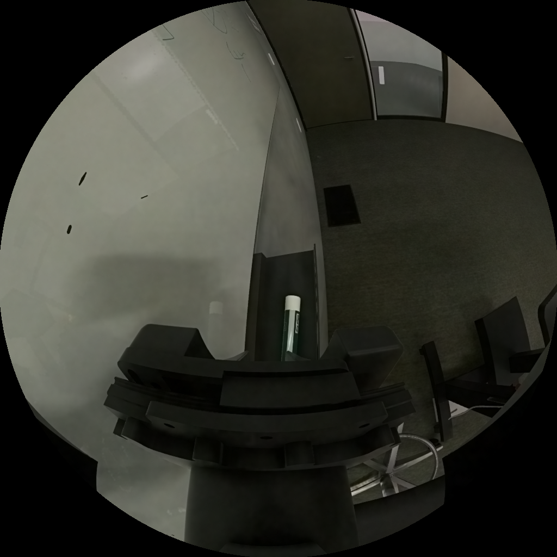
Operator: From where the camera is, is the spot at pixel (153, 100) the more distant one compared to the green marker located at (289, 319)?
(A) Yes
(B) No
Robot: B
Operator: Camera-to-spot at pixel (203, 138) range?
(A) 16 cm
(B) 3 cm
(C) 9 cm
(D) 5 cm
Robot: A
Operator: the spot at pixel (417, 418) further from lens than the spot at pixel (247, 349)
(A) No
(B) Yes
Robot: B
